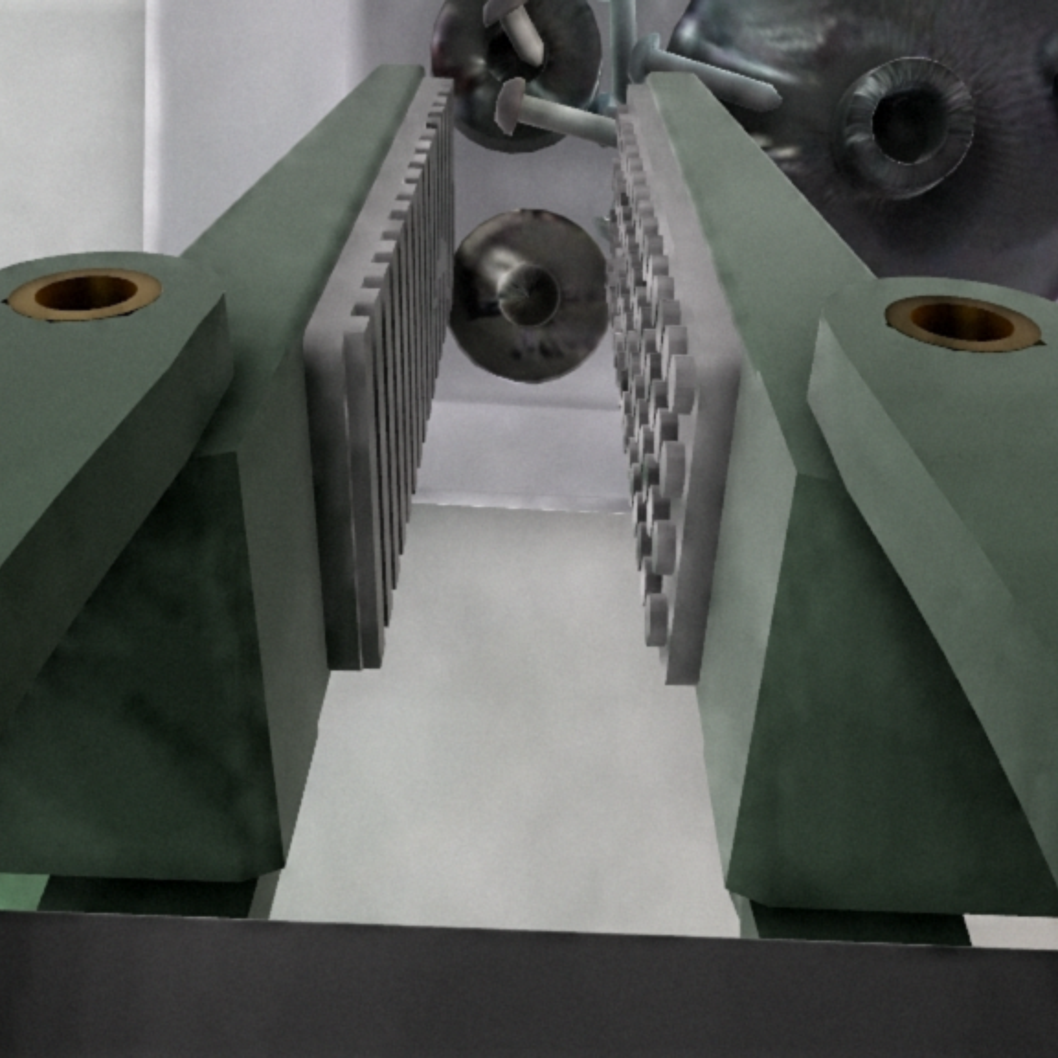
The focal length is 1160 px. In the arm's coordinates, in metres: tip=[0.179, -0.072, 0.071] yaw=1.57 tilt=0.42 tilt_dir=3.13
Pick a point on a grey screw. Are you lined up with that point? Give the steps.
Grey screw: at (597, 127)
Spot straight below the gripper: (531, 212)
Offset right in the image ~ 0.007 m
Offset up in the image ~ 0.007 m
Image right, in the arm's axes = (cos(yaw), sin(yaw)) = (cos(1.57), sin(1.57)) = (0.001, 1.000)
Image up, in the arm's axes = (-sin(yaw), cos(yaw)) = (-1.000, 0.001)
Move = offset right * image right + offset up * image up = 0.007 * (0.001, 1.000) + 0.007 * (-1.000, 0.001) = (-0.007, 0.007) m
Target = tip + move = (0.179, -0.072) + (-0.007, 0.007) = (0.172, -0.065) m
Distance to move = sqrt((-0.007)**2 + 0.007**2) = 0.010 m
Lined up (within 0.02 m)? 0.010 < 0.02, so yes
